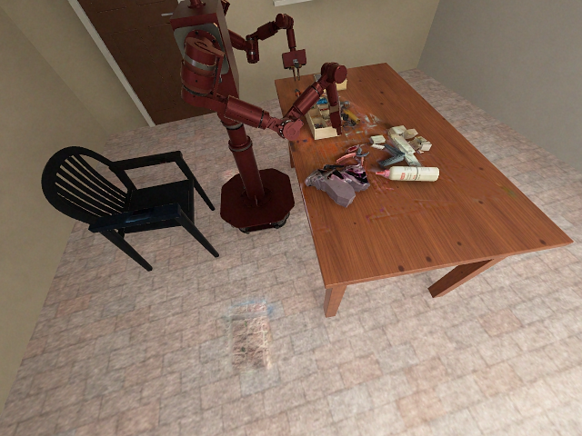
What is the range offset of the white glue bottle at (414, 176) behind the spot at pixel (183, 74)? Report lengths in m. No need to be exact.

approximately 0.3 meters

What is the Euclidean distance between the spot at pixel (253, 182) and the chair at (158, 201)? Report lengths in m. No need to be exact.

approximately 0.7 meters

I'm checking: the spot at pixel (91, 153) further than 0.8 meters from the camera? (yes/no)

yes

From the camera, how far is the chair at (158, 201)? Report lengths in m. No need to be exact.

approximately 1.5 meters

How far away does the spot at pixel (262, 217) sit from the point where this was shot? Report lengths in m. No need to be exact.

approximately 1.6 meters

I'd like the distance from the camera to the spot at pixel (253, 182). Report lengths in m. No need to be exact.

approximately 1.5 meters

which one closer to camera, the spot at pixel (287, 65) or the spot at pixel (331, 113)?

the spot at pixel (331, 113)

